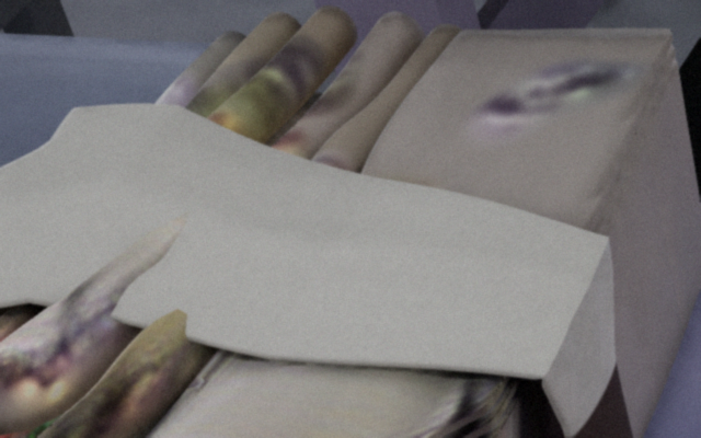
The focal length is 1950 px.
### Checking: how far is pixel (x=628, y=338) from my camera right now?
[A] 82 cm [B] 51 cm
[A] 82 cm

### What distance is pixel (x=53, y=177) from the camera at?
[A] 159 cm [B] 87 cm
[B] 87 cm

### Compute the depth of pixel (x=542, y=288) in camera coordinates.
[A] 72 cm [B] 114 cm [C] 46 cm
[A] 72 cm

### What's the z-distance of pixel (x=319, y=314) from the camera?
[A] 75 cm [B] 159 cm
[A] 75 cm

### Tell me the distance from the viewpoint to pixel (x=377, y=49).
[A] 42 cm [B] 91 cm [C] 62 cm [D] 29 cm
[B] 91 cm

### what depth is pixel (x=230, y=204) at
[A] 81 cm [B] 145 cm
[A] 81 cm

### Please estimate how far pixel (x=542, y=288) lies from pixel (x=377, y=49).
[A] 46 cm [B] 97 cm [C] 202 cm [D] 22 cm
[D] 22 cm

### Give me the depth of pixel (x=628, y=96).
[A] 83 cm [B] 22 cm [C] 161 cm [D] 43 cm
[A] 83 cm

